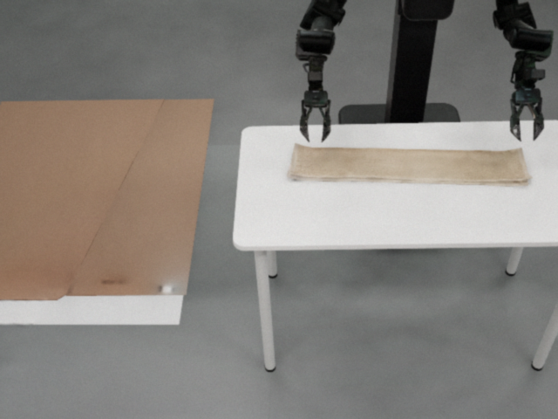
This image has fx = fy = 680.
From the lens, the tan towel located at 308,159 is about 2.34 m away.
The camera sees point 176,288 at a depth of 2.96 m.
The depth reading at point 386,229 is 2.11 m.
